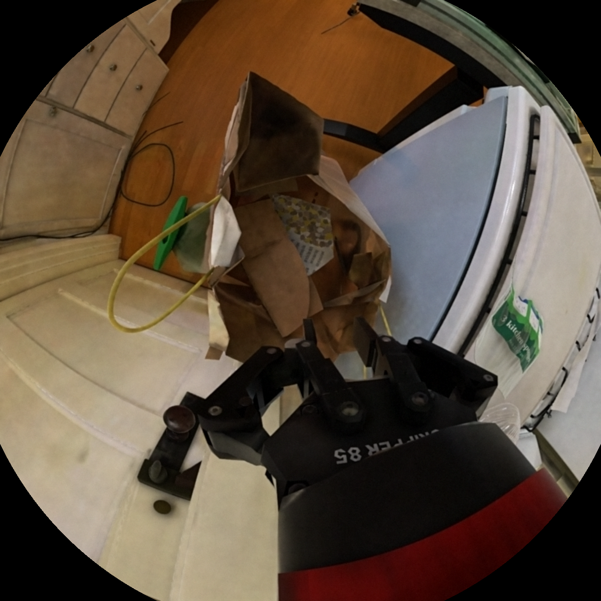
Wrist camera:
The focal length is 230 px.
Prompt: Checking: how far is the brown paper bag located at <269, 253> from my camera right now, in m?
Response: 0.314 metres

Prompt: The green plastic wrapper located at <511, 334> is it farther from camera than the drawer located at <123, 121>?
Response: nope

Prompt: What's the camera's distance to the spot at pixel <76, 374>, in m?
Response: 0.312 metres

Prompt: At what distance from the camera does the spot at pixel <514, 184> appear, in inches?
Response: 5.6 inches

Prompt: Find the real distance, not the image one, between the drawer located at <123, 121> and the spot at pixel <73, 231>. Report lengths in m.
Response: 0.585 metres

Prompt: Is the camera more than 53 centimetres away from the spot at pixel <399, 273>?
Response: nope

